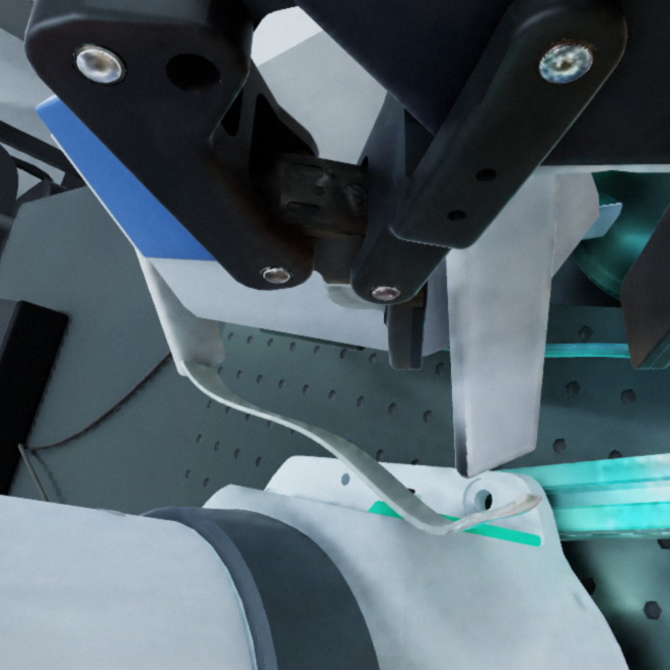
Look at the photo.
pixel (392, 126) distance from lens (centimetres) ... 10.8
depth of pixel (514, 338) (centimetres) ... 17.8
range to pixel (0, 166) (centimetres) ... 185.8
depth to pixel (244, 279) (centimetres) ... 11.8
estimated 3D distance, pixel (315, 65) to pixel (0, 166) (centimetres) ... 195.2
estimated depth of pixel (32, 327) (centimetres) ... 76.7
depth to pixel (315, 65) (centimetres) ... 15.2
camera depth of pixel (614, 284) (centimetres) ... 30.8
